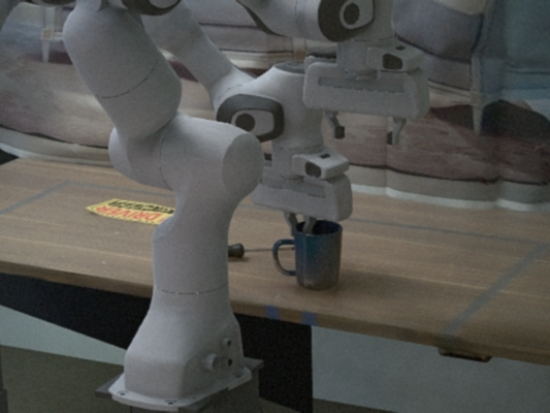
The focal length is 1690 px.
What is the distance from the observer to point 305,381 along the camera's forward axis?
3764 millimetres

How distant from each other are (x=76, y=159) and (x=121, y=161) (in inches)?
48.00

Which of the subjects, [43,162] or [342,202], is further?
[43,162]

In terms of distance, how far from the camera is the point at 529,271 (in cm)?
291.8

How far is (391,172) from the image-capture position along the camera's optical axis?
3347 mm

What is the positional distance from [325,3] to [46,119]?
1.326 metres

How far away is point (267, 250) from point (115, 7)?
0.890 m

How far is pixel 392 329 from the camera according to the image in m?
2.690

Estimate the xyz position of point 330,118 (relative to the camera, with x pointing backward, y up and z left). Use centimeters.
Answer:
(-264.0, 13.8, -8.7)

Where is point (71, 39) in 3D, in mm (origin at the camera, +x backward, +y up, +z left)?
(-2218, 219, 267)

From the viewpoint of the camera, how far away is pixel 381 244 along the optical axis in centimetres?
307.7

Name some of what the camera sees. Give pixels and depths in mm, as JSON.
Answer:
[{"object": "dark blue cup", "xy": [313, 275], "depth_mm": 2829}, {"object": "yellow bumper sticker", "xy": [128, 211], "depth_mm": 3302}]

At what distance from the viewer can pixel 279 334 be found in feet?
12.346

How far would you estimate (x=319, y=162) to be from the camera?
2.769 meters

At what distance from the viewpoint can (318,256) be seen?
281.6 centimetres

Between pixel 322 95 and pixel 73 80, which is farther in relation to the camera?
pixel 73 80

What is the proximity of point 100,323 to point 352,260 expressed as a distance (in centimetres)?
115.4

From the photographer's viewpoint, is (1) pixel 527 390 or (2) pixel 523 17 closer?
(2) pixel 523 17
